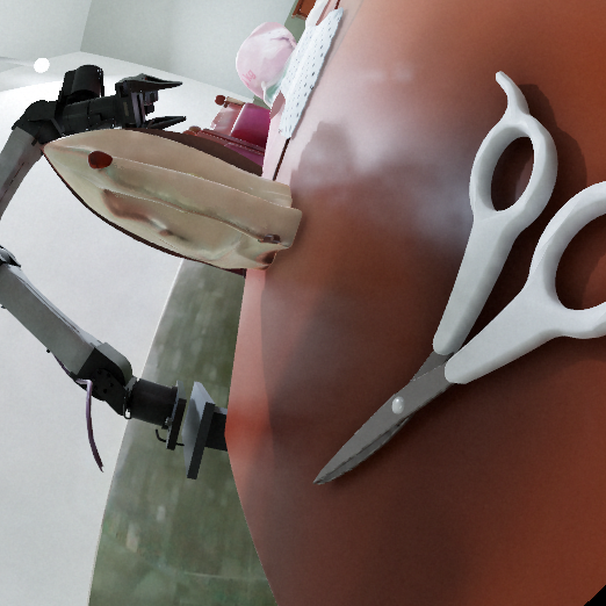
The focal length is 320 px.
Of the two, the spot at (151, 229) and the scissors at (492, 228), the farther is the spot at (151, 229).
Of the two, the white polka dot fabric at (317, 48) and the plastic bag at (261, 62), the farther is the plastic bag.
Of the two, the clothes iron at (174, 173) and the spot at (201, 149), the farther is the spot at (201, 149).
Of the two, the spot at (153, 240) and the spot at (594, 319), the farther is the spot at (153, 240).
Of the two, the spot at (265, 128) and the spot at (511, 330), the farther is the spot at (265, 128).
